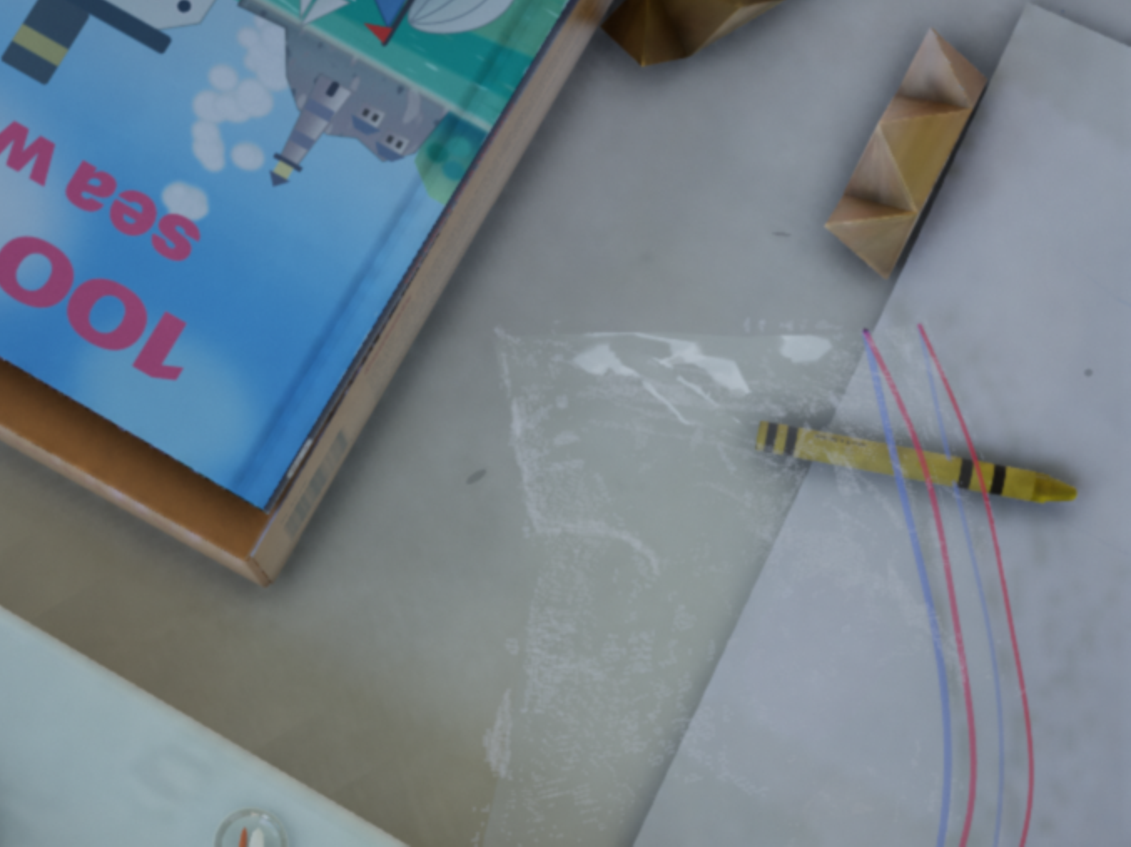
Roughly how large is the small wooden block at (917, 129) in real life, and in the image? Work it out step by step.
True size: about 6.2 cm
Edges: (855, 253), (957, 51)
Size in pixels = sqrt((957 - 855)^2 + (253 - 51)^2) = 226 px
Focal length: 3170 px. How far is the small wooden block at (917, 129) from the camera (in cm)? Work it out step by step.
Depth = focal length * true size / size in pixels = 3170 * 6.2 / 226 = 87.0 cm
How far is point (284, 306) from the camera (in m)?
0.81
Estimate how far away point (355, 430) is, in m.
0.85
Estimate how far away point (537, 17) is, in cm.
81.9
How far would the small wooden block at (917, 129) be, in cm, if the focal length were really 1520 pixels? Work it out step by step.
Depth = focal length * true size / size in pixels = 1520 * 6.2 / 226 = 41.7 cm
